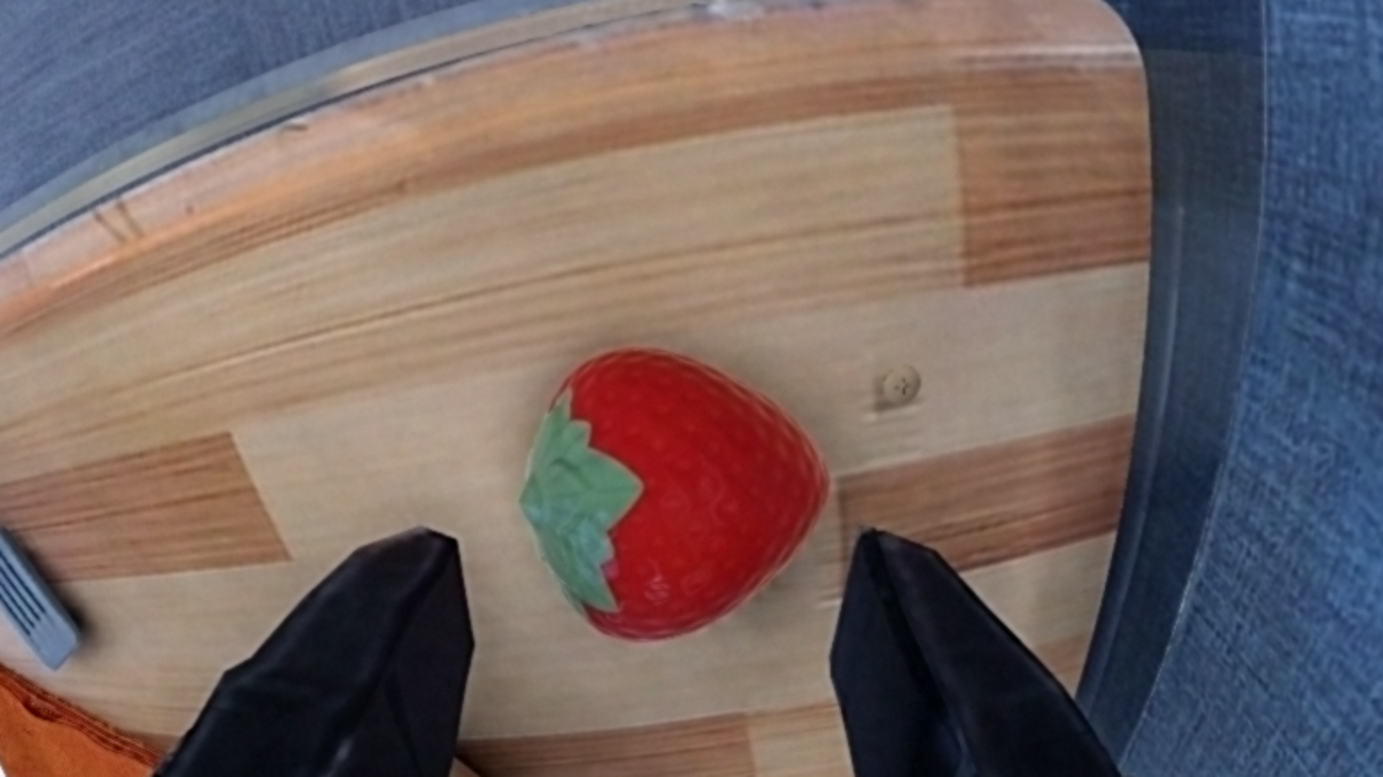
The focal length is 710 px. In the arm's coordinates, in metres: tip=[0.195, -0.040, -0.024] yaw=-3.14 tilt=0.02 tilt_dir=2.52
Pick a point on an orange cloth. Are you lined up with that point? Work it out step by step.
Orange cloth: pixel (25, 730)
Going straight down, the gripper lands at: (647, 464)
Gap right in the picture ~ -0.222 m
Gap up in the picture ~ -0.113 m
Picture right, in the arm's axes = (cos(yaw), sin(yaw)) = (cos(-3.14), sin(-3.14)) = (-1.000, -0.002)
Picture up, in the arm's axes = (-sin(yaw), cos(yaw)) = (0.002, -1.000)
Move = gap right * picture right + gap up * picture up = -0.222 * (-1.000, -0.002) + (-0.113) * (0.002, -1.000) = (0.222, 0.113) m
Target = tip + move = (0.195, -0.040) + (0.222, 0.113) = (0.417, 0.073) m
Distance to move = sqrt(0.222**2 + 0.113**2) = 0.249 m
Lined up (within 0.02 m)? 0.249 >= 0.02, so no
